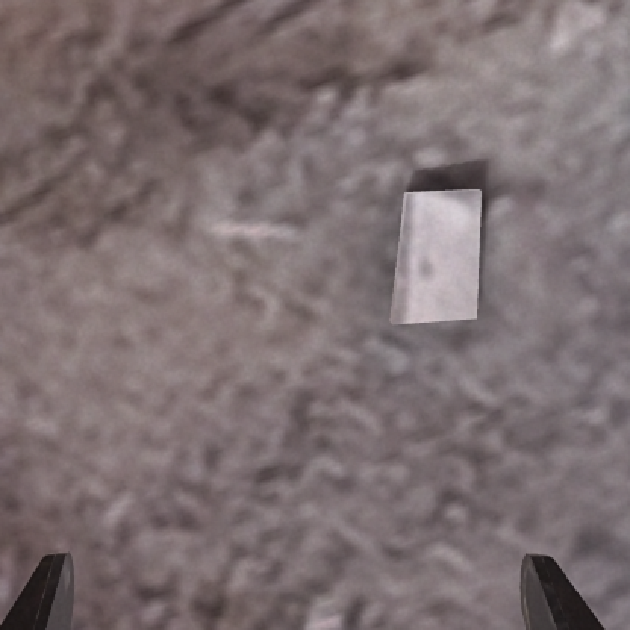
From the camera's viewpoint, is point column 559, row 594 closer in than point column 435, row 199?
yes
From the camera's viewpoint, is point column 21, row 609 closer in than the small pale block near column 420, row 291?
yes
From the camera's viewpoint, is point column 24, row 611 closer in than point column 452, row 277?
yes
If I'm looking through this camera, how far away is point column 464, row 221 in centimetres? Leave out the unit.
21.8
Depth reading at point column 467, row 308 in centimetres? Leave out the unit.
22.0
